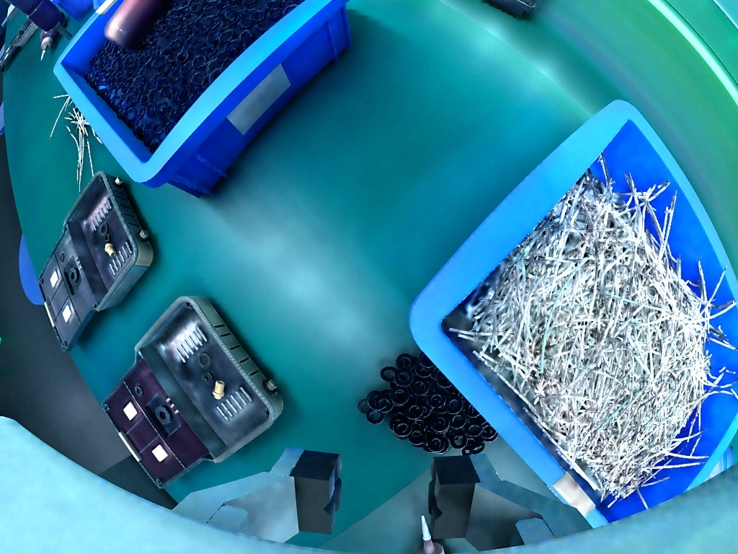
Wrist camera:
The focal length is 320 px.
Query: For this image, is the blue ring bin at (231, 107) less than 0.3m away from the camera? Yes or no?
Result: yes
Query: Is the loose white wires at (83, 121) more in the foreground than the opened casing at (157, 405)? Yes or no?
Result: no
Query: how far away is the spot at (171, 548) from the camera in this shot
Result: 0.025m
